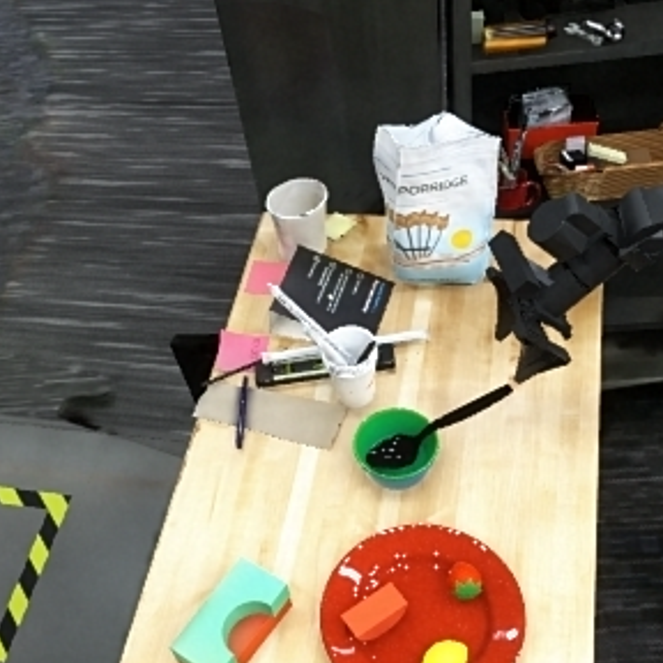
I'm wondering how far the spot at column 371, row 516 is from the black spoon at column 390, row 450. In metres, please. Leave out the unit.
0.10
whats closer to the camera the spot at column 486, row 417 or the light grey cup at column 298, row 203
spot at column 486, row 417
Compute the depth of the black spoon at column 390, row 450 in camera coordinates. In metres, please. Leave out the unit.
1.38
Can you tell how far the spot at column 88, row 392 is from the camera in metres? Leave out the unit.
2.83
camera to the spot at column 608, row 500 longer than camera to the spot at column 132, row 318?
nope
What distance separates the spot at column 445, row 588 from the camera in metres? Leave out the unit.
1.25
